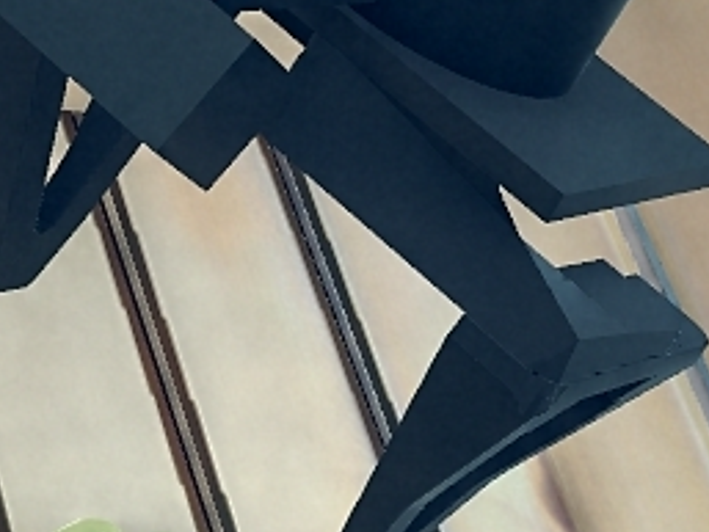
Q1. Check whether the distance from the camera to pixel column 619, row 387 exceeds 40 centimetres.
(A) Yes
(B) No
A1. A

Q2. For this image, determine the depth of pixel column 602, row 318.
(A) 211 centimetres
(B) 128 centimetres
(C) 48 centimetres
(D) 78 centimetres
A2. C

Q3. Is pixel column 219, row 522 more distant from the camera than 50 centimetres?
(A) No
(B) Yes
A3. B

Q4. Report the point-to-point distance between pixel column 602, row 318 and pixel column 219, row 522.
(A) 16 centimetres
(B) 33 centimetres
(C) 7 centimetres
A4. B

